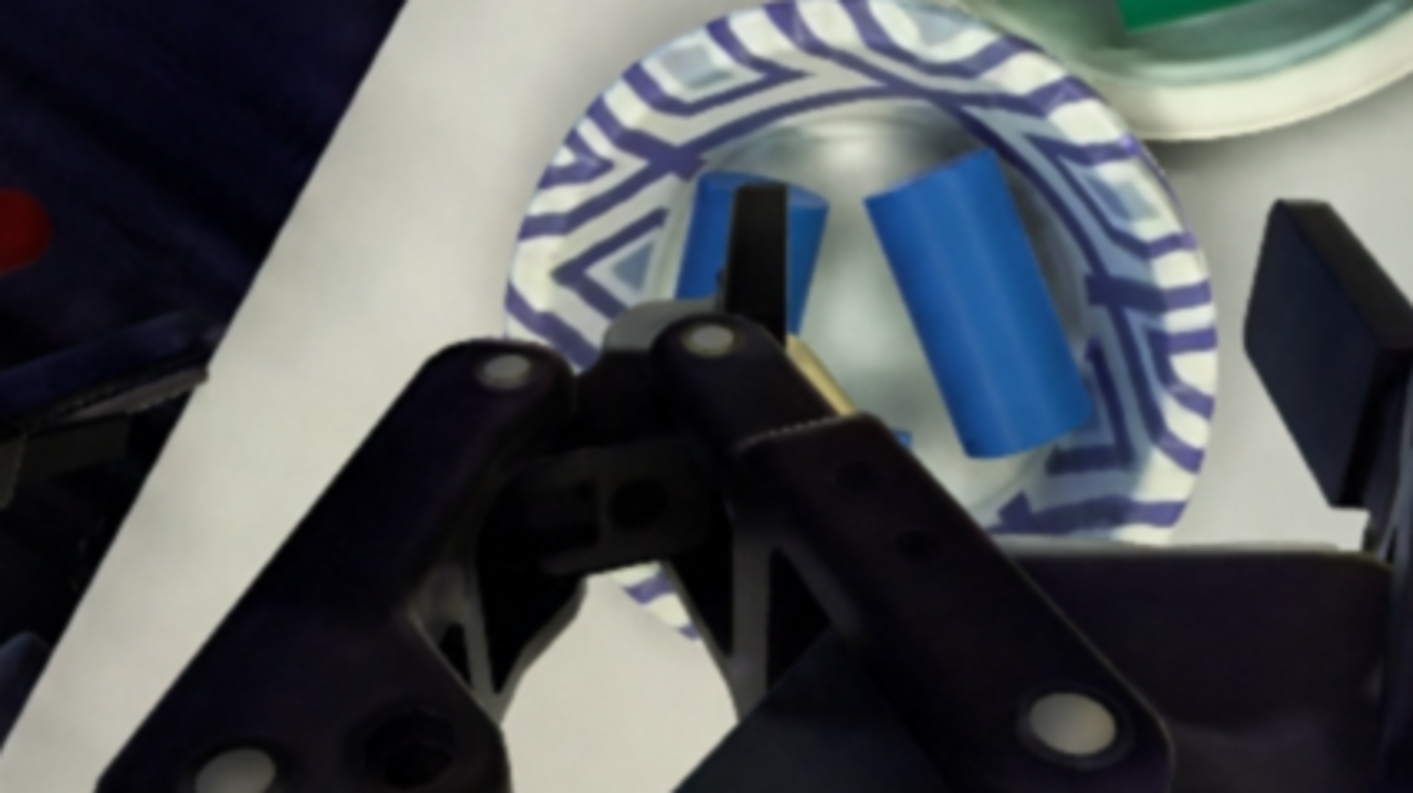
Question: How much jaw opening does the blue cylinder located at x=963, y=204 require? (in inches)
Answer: The blue cylinder located at x=963, y=204 measures 1.1 inches across.

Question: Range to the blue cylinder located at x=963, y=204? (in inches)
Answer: Measured from the camera, the blue cylinder located at x=963, y=204 is 10.3 inches away.

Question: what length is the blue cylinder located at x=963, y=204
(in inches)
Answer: The estimate for the length of the blue cylinder located at x=963, y=204 is 2.4 inches.

